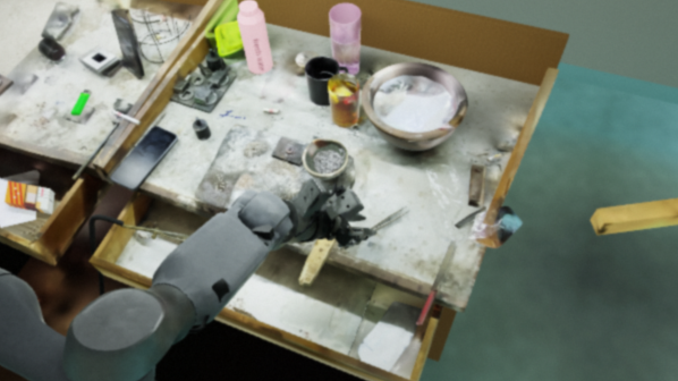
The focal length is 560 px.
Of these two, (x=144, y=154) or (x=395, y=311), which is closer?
(x=395, y=311)

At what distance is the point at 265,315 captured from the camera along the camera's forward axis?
121.0 cm

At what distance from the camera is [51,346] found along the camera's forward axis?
60.0 centimetres

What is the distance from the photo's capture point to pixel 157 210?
135.9 cm

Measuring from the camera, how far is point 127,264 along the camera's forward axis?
4.238 ft

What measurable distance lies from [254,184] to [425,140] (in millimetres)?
371

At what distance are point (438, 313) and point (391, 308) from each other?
110mm

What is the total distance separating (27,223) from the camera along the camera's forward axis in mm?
1363

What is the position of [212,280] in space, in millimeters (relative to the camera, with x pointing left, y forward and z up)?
(162, 722, -115)

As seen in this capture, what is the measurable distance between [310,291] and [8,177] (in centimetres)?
83.8

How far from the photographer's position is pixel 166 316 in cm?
60.9

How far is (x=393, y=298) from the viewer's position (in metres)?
1.213

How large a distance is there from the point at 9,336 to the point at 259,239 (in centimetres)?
33.8

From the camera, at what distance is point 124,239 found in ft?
4.276

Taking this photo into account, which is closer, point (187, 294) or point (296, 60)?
point (187, 294)

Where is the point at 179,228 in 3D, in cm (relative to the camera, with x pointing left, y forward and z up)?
(37.5, 133.0, -8.9)

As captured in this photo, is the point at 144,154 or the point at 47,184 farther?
the point at 47,184
